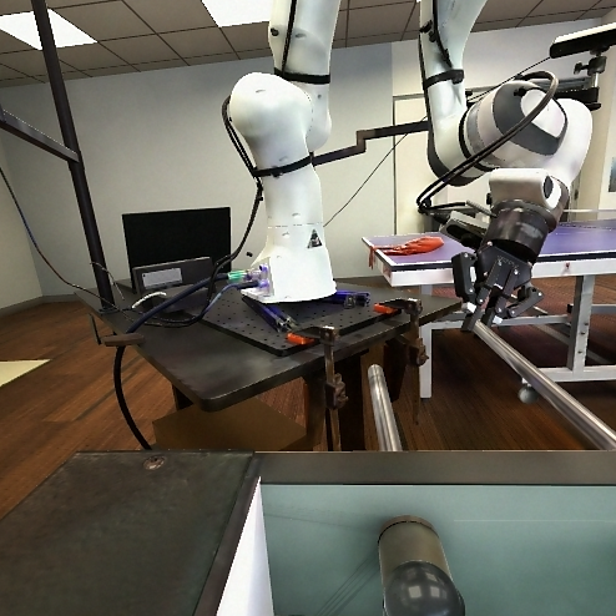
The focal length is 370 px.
### quick q: the foosball rod at (417, 564) under 20 cm from the cam?
a: Yes
b: No
a

### The point at (372, 342) and the point at (181, 476): which one is nearer to the camera?
a: the point at (372, 342)
b: the point at (181, 476)
b

### Of the two, the point at (293, 357) and the point at (86, 544), which one is farther back?
a: the point at (86, 544)
b: the point at (293, 357)
b

### i need the depth for the point at (329, 289)
a: 138 cm
b: 498 cm
c: 262 cm
d: 73 cm
d

### In this image, which is closer: the point at (486, 334) or the point at (89, 518)?
a: the point at (486, 334)
b: the point at (89, 518)
b

### Length of the straight line joining the point at (329, 289) and the foosball rod at (417, 564)?
a: 127 cm
b: 60 cm
c: 269 cm
b

